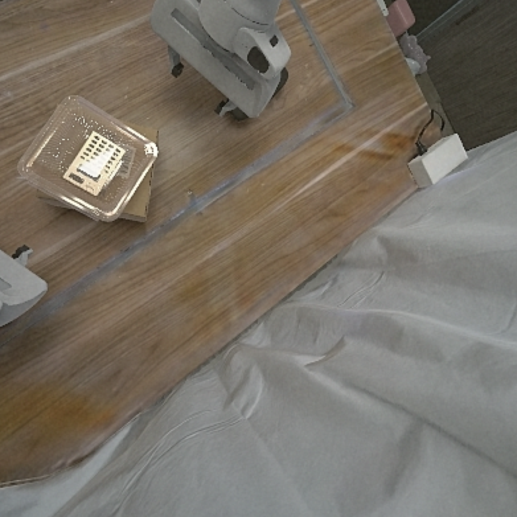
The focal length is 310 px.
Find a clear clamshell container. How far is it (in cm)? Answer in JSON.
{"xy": [82, 155], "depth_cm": 41.5}
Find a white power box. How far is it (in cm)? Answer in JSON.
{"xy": [443, 152], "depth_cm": 75.7}
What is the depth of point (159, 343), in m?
0.594
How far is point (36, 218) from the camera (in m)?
0.535
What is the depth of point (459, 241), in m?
0.447
